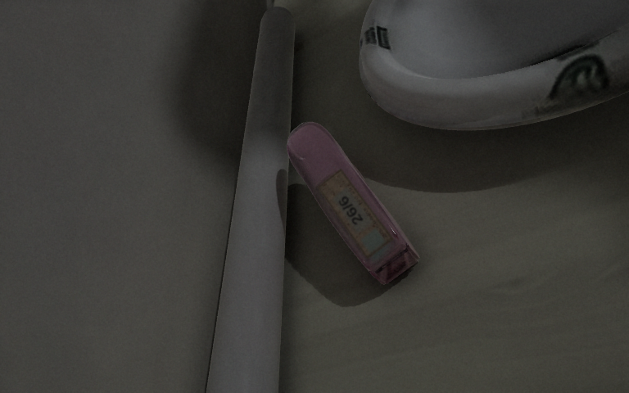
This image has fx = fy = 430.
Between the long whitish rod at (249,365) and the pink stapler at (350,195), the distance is 9.4 centimeters.
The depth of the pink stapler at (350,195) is 21.3 centimeters.
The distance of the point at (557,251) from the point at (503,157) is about 6.0 centimeters.
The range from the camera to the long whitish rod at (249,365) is 20.3 centimeters.
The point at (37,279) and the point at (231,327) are 8.7 centimeters apart.
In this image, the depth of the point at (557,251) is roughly 18.4 centimeters.
